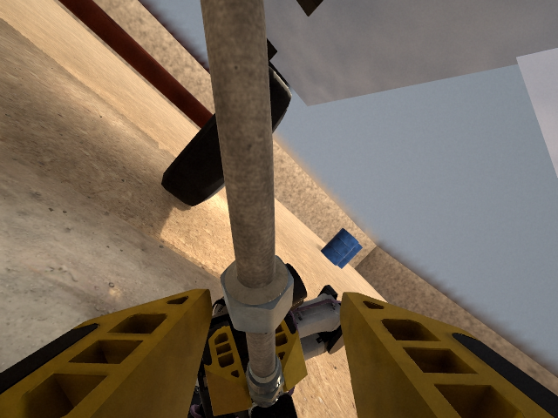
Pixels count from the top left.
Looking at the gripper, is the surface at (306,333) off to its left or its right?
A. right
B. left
A
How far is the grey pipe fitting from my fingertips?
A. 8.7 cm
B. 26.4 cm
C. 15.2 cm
A
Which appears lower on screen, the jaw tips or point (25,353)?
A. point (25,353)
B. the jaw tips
A
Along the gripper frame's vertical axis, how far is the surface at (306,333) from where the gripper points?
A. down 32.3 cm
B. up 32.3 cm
A
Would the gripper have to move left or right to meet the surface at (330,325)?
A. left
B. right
B
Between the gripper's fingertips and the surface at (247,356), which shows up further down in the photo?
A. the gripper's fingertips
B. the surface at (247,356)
B
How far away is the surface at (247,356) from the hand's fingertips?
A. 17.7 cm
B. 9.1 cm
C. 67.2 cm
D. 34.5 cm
A
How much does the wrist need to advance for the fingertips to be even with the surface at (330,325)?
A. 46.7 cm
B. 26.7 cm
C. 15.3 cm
B
